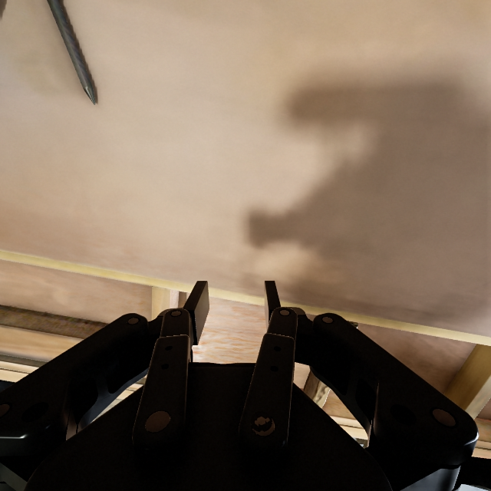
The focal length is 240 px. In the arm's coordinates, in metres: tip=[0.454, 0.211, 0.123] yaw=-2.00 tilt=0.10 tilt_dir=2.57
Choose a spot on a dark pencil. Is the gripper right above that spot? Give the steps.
Dark pencil: pixel (74, 53)
Going straight down, the gripper lands at: (243, 241)
Gap right in the image ≈ -0.129 m
Gap up in the image ≈ 0.160 m
Image right, in the arm's axes = (cos(yaw), sin(yaw)) = (cos(-2.00), sin(-2.00)) = (-0.416, -0.909)
Image up, in the arm's axes = (-sin(yaw), cos(yaw)) = (0.909, -0.416)
Move = gap right × image right + gap up × image up = -0.129 × (-0.416, -0.909) + 0.160 × (0.909, -0.416) = (0.199, 0.051) m
Goal = tip + move = (0.454, 0.211) + (0.199, 0.051) = (0.653, 0.262) m
Length of the move = √(0.199² + 0.051²) = 0.205 m
Lined up (within 0.02 m)? 0.205 ≥ 0.02, so no
